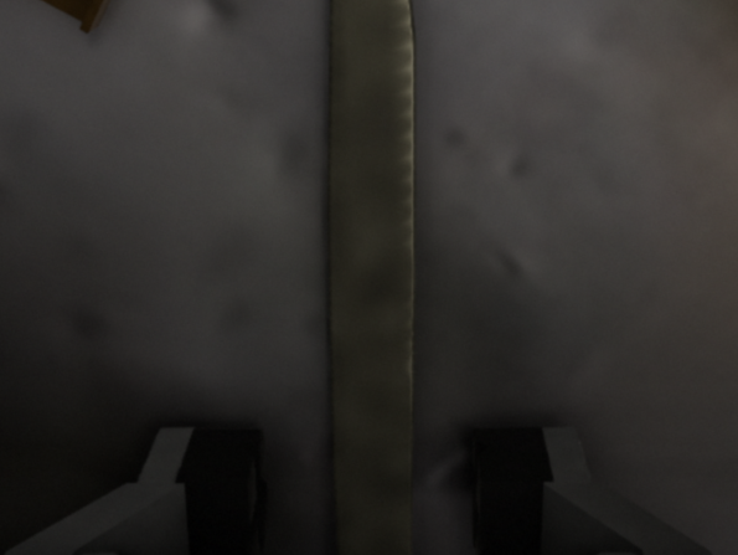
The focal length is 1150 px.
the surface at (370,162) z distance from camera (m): 0.154
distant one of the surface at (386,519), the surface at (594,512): surface at (386,519)
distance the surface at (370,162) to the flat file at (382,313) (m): 0.022
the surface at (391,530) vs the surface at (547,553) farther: surface at (391,530)
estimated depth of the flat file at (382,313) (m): 0.161
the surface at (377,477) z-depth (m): 0.171
